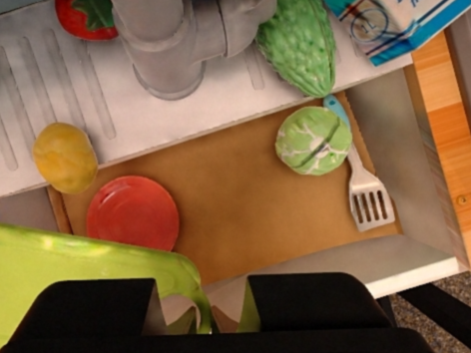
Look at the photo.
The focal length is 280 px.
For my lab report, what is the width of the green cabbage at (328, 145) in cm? 6 centimeters
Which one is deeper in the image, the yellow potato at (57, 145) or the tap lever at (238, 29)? the yellow potato
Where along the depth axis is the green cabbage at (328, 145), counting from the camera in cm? 22 centimeters
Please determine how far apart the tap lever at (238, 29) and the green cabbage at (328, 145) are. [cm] 13 centimeters
